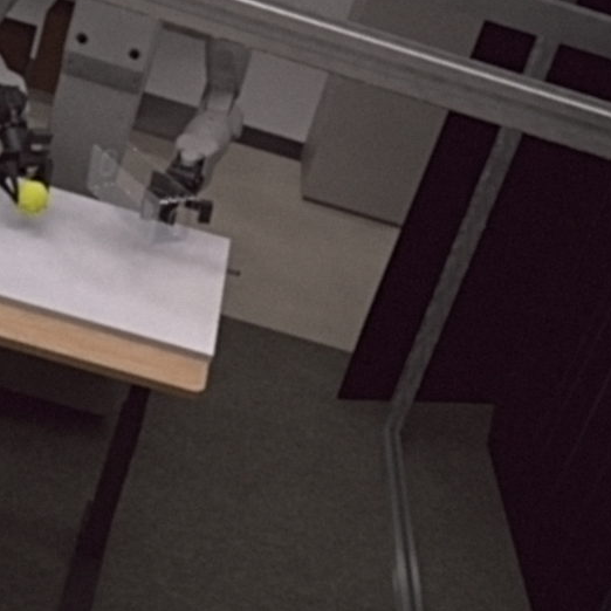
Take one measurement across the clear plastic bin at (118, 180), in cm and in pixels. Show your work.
Physical span ≈ 12.2 cm
Edges: (118, 216), (161, 168)
Apparent span = √((161 - 118)² + (216 - 168)²) = 64 px
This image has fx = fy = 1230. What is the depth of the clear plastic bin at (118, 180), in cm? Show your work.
Depth = focal length · physical span / apparent span = 1230 · 12.2 / 64 = 234.5 cm
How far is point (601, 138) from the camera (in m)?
1.26
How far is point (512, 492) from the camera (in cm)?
325.6
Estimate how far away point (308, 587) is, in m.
2.76
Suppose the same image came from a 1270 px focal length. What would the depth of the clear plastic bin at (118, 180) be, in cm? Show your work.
Depth = focal length · physical span / apparent span = 1270 · 12.2 / 64 = 242.1 cm
